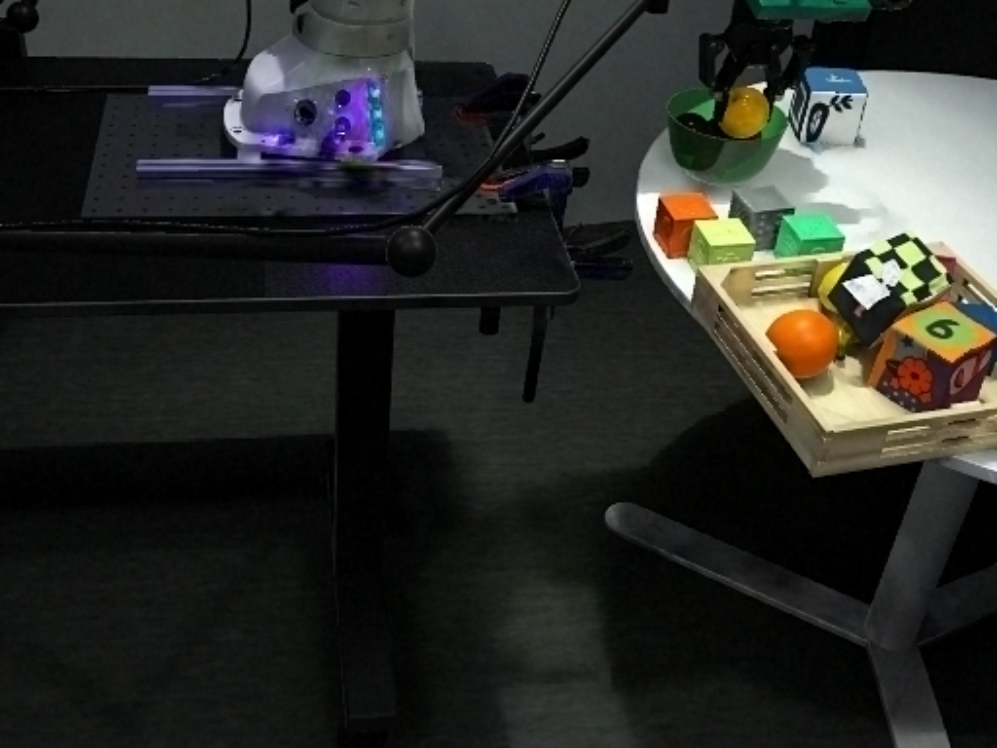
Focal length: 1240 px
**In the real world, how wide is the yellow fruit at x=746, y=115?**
0.05m

